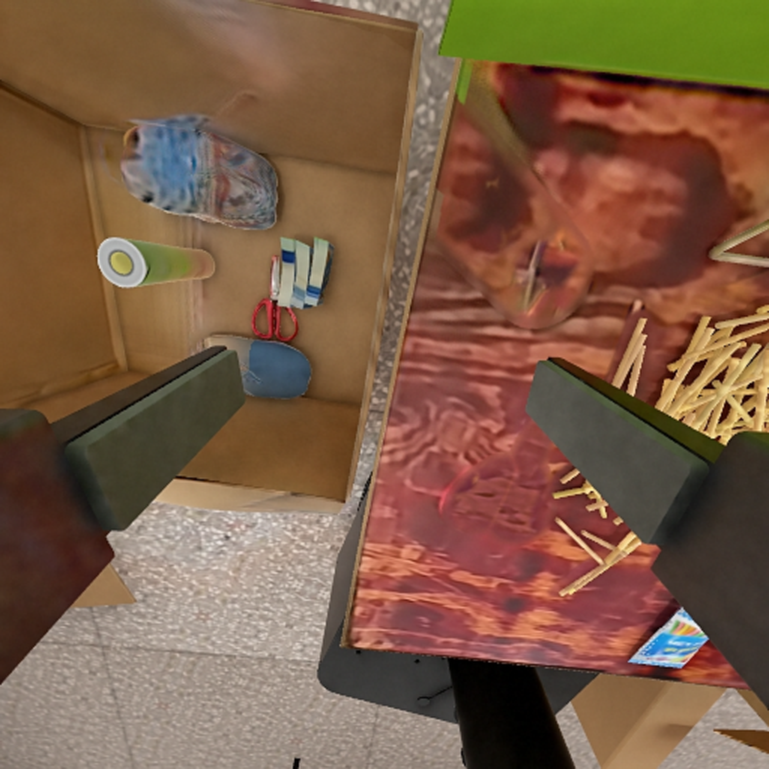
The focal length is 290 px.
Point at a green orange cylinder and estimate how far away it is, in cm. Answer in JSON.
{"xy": [116, 266], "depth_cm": 37.2}
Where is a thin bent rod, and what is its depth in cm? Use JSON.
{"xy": [753, 260], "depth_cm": 18.7}
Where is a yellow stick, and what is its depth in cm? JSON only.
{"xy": [718, 359], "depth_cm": 20.2}
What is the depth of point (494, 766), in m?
0.408
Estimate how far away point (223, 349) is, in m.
0.084
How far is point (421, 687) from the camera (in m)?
0.655
